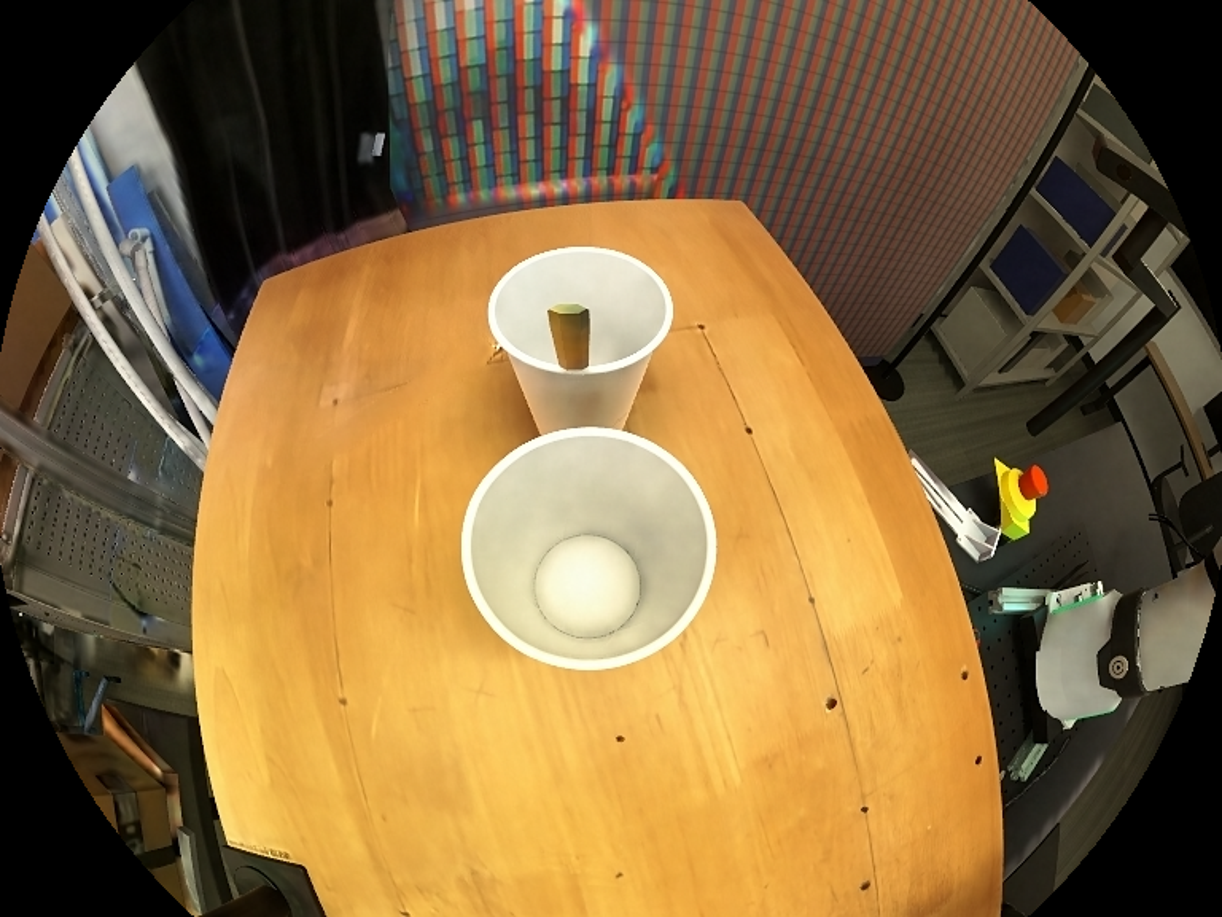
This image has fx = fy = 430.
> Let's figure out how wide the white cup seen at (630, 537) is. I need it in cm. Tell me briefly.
Maybe 8.9 cm.
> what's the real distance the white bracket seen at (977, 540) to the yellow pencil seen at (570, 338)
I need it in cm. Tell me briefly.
roughly 54.1 cm
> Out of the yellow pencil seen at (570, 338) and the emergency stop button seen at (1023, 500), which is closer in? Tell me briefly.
The yellow pencil, it seems.
